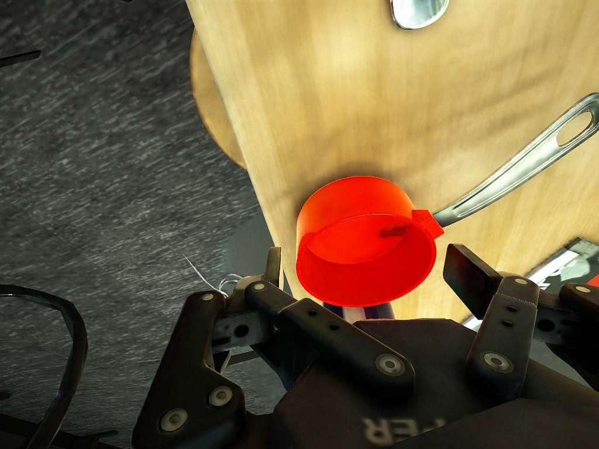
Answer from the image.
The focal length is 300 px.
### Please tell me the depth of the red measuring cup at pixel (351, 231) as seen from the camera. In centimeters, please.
18.3cm

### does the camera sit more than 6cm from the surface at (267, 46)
Yes

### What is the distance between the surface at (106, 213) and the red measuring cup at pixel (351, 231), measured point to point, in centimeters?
156.0cm

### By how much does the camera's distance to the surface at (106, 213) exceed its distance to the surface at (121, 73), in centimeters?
40.0cm

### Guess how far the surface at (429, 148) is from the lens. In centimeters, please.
15.2cm

